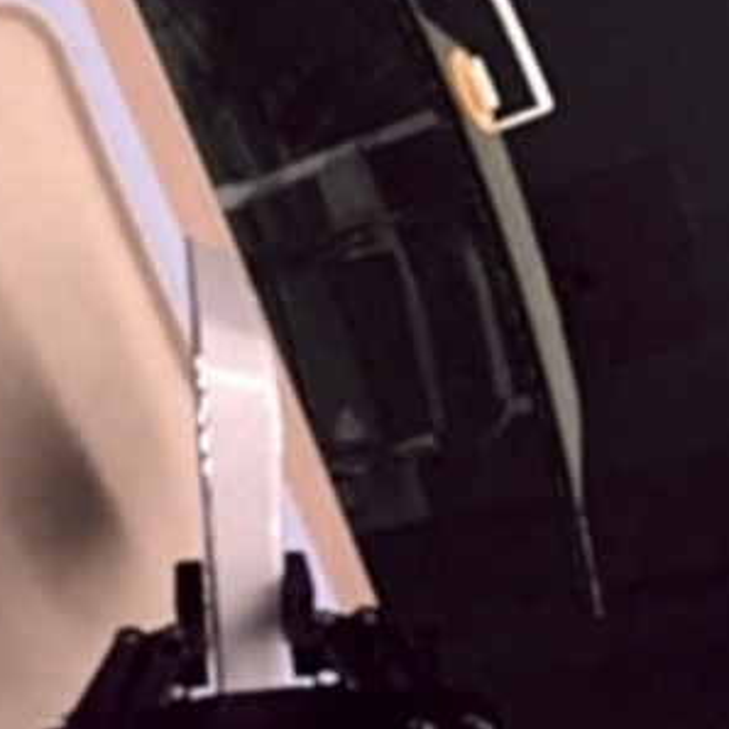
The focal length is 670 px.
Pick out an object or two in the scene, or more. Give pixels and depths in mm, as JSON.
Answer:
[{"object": "white dish", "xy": [255, 534], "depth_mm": 154}]

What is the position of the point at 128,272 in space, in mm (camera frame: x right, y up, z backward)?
(-131, 50, -353)

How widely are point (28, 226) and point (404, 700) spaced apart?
27.1 centimetres

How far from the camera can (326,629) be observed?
0.150 m

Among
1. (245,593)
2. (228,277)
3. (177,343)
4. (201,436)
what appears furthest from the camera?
(177,343)

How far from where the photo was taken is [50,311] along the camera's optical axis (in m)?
0.292

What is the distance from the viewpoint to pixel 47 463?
273mm

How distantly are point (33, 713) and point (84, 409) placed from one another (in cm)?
14.7

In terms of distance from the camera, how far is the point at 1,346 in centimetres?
26.0

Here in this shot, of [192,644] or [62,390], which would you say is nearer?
[192,644]

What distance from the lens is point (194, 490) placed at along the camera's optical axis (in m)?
0.369

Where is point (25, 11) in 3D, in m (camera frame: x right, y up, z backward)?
(-0.181, 0.193, -0.294)

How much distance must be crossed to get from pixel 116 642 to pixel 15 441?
0.513 feet

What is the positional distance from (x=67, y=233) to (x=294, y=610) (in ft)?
0.793

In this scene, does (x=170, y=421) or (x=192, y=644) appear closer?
(x=192, y=644)

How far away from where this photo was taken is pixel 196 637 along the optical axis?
0.146 m

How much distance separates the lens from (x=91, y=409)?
30.6 centimetres

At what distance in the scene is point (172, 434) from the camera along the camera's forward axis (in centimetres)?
36.1
